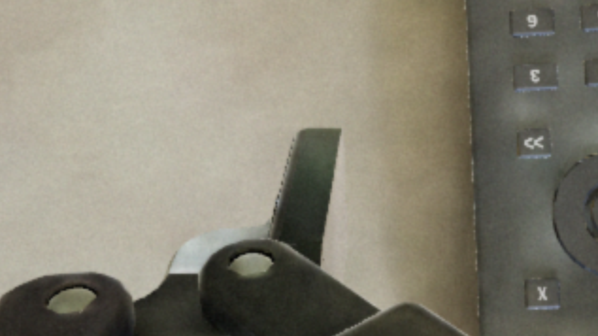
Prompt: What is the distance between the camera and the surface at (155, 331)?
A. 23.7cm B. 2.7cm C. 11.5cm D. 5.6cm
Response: C

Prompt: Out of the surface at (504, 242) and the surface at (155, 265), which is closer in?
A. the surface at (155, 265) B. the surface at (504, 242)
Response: B

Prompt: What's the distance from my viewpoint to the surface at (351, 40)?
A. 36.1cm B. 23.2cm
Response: B

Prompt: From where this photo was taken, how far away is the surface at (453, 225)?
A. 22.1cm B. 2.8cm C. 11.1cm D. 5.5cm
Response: A

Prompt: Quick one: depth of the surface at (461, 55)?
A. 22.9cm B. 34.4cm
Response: A

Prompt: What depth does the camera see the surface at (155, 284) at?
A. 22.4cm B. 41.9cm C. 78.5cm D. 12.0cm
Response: A

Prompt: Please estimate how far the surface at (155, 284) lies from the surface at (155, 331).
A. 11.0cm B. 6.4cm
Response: A

